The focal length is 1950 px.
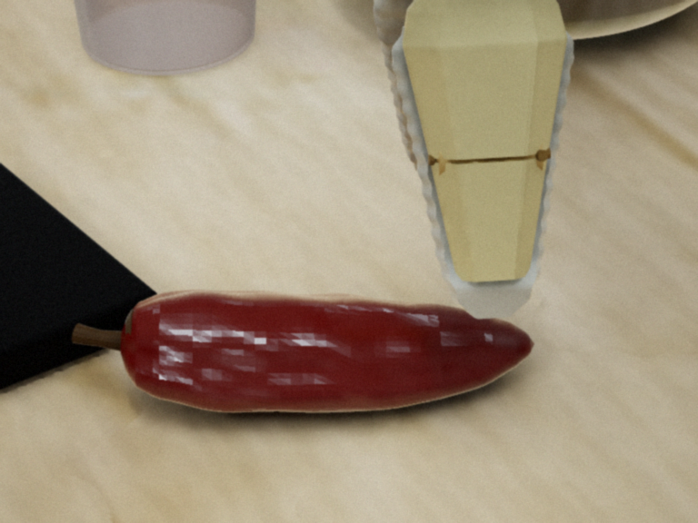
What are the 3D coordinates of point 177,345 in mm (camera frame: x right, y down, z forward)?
(-54, 26, 611)

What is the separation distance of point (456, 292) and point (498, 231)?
0.87 inches

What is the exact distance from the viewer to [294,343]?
0.611m

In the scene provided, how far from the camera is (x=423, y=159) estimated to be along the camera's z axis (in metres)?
0.565

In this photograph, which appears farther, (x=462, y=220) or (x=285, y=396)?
(x=285, y=396)

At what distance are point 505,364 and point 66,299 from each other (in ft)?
0.492

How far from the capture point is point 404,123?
627 millimetres

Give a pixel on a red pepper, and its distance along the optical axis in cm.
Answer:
(207, 367), 61.0 cm

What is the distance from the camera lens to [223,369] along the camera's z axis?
61.0 centimetres

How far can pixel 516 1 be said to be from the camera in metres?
0.548

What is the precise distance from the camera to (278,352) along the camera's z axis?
609 mm

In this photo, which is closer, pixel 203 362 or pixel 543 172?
pixel 543 172

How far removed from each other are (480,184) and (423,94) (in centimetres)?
3.0

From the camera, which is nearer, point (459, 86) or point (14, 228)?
point (459, 86)

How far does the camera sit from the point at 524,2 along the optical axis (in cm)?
54.9

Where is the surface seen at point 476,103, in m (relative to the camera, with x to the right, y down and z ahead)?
(0.036, -0.045, 0.550)

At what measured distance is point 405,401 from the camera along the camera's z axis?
2.013 feet

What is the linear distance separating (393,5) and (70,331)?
0.510 feet
